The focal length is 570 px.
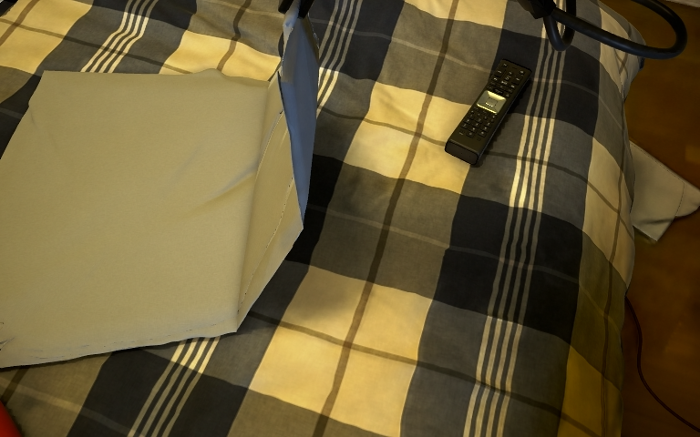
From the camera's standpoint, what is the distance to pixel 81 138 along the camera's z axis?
73.5cm

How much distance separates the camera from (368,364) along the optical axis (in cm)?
59.1

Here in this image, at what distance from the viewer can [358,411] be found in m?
0.561

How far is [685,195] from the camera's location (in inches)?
59.34

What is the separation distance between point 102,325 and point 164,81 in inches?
14.31

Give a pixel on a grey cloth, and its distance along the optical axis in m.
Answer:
(100, 257), 0.641 m

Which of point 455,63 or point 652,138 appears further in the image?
point 652,138

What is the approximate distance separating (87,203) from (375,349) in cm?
38.0

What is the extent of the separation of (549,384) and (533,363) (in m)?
0.025

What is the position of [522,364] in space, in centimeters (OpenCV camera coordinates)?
(18.1, 15.3, 59.8)

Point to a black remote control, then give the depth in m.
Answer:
(502, 86), 0.794 m

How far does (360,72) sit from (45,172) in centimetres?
44.0

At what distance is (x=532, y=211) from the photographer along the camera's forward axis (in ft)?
2.317

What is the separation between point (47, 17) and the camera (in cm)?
85.8

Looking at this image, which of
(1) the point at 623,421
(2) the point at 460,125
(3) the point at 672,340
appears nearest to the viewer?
(2) the point at 460,125

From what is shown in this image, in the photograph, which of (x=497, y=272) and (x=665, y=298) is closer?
(x=497, y=272)

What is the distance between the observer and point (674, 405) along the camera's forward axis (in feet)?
3.974

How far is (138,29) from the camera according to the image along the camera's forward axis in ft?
2.794

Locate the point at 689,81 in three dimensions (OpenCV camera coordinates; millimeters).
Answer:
(1049, -424, 1766)
